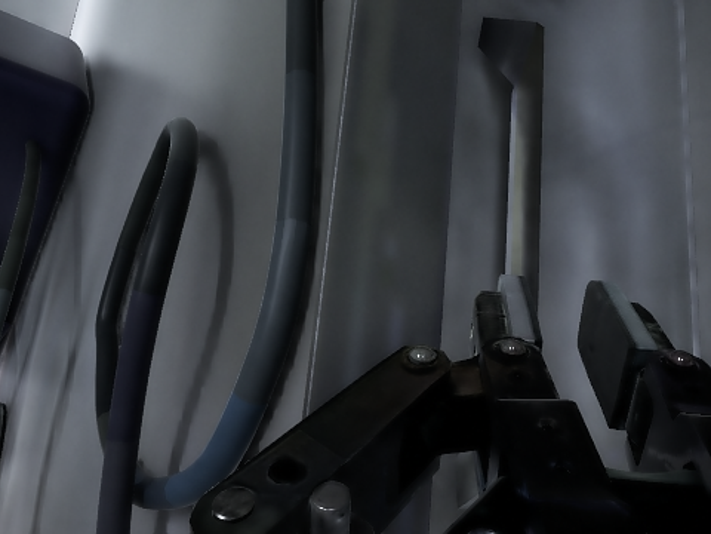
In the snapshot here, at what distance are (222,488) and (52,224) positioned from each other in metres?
0.470

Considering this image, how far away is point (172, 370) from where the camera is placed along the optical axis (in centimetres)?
20.3

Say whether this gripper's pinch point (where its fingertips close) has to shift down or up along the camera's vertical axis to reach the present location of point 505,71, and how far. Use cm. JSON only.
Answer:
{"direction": "up", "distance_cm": 7.8}

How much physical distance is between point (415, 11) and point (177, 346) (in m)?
0.128

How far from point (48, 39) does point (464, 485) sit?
1.687 ft

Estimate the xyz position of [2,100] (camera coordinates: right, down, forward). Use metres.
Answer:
(-0.241, -0.114, 0.434)

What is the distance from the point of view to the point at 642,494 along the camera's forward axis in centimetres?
8.8

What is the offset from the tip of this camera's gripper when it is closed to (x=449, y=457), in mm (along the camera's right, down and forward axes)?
(-24, 47, 23)

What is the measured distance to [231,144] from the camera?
0.681 feet

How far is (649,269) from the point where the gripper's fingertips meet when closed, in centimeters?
14.0

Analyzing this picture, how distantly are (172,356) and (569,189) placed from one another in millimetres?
166

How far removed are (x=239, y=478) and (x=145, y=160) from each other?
24.0cm

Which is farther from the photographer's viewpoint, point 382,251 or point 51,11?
point 51,11

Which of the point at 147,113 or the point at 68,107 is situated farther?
the point at 68,107

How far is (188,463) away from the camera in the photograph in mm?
175

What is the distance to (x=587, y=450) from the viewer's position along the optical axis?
88 mm

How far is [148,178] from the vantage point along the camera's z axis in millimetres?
257

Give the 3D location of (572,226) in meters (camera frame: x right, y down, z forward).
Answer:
(0.089, -0.017, 0.245)

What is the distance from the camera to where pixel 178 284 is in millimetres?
218

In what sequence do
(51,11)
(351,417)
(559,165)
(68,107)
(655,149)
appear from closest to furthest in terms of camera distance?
(351,417)
(559,165)
(655,149)
(68,107)
(51,11)

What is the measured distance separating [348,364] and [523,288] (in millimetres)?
48

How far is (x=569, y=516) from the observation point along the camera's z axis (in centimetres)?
7.3

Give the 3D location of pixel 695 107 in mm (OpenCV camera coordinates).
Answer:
(188, -88, 328)

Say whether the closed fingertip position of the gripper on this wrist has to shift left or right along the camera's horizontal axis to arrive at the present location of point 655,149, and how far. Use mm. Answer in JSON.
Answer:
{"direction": "right", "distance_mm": 97}

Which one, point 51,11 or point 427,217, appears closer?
point 427,217

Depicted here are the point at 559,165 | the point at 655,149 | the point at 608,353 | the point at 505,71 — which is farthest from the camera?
the point at 655,149

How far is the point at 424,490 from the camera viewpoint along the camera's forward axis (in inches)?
5.84
